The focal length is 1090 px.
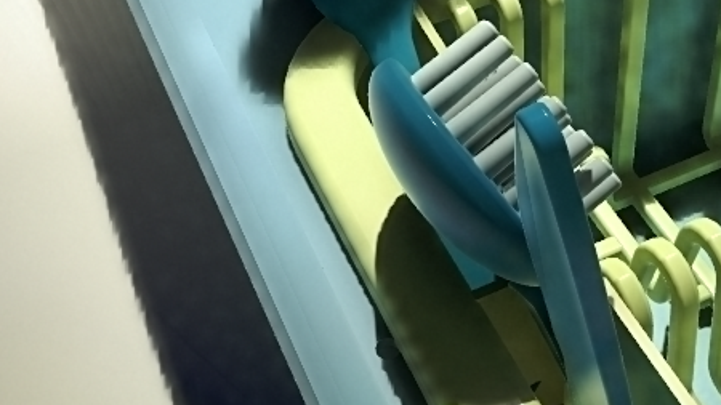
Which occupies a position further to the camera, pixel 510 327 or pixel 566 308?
pixel 510 327

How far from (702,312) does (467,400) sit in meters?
0.101

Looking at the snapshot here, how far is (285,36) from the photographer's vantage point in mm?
206

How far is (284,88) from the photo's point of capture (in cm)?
19.0

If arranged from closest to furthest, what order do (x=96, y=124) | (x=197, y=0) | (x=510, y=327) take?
(x=510, y=327) < (x=197, y=0) < (x=96, y=124)

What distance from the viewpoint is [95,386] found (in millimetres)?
278

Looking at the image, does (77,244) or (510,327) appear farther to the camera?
(77,244)

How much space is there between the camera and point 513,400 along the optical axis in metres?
0.145

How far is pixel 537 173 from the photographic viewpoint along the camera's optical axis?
0.291 ft

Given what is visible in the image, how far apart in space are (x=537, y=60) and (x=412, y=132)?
0.096 m

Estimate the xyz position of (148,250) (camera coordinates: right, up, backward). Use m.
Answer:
(-0.058, -0.013, -0.304)

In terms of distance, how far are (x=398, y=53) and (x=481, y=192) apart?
0.067 m

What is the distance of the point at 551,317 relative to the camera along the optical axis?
0.122 metres

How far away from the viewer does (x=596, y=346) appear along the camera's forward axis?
0.099m

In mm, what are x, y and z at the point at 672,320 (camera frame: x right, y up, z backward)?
(52, -20, -178)

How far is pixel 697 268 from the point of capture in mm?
227
